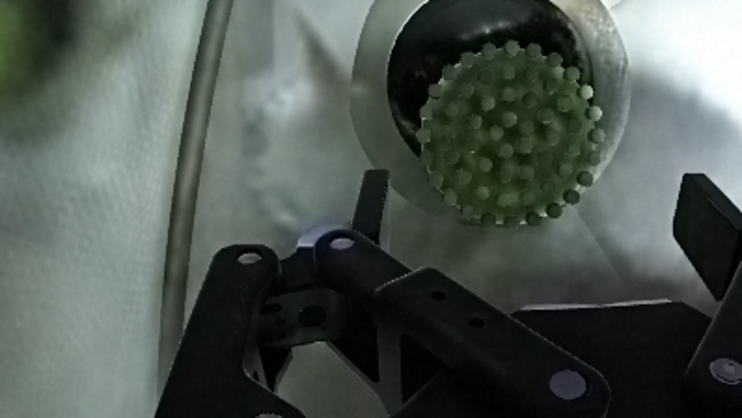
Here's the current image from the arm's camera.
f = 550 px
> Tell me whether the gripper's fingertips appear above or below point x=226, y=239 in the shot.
above
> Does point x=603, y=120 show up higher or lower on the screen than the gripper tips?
higher
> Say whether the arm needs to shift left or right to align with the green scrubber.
left
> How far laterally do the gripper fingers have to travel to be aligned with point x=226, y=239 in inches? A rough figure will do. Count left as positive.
+5
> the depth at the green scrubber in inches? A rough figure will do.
7
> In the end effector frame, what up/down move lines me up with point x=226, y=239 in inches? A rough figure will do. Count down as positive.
+2
